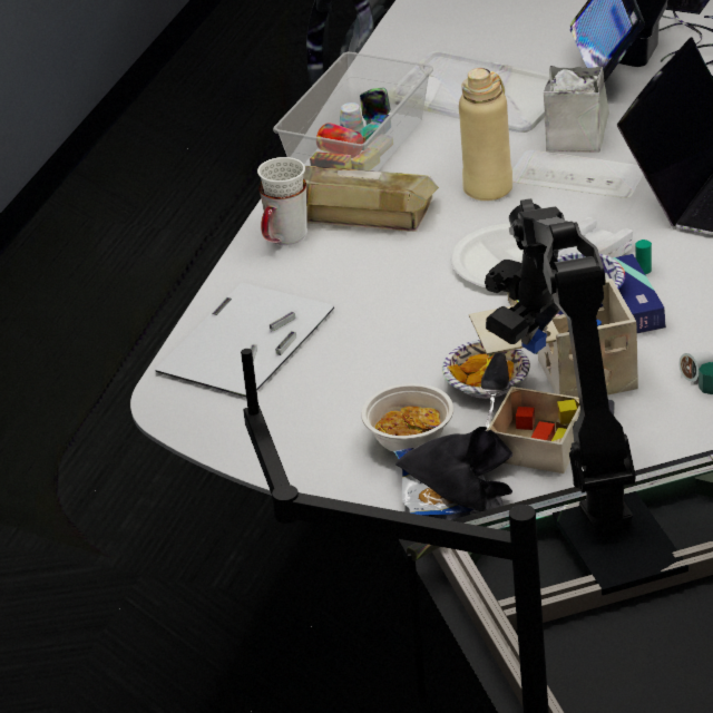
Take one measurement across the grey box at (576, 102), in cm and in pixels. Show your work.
True span ≈ 17.0 cm
Edges: (576, 66), (576, 152)
Apparent span = 152 − 66 = 86 px
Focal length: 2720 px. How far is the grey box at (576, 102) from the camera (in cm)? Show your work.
Distance from the camera = focal length × true span / apparent span = 2720 × 17.0 / 86 = 537.7 cm
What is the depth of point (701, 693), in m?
3.880
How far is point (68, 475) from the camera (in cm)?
587.3
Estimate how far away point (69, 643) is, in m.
5.418
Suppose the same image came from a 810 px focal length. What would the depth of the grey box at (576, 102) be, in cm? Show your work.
Distance from the camera = focal length × true span / apparent span = 810 × 17.0 / 86 = 160.1 cm
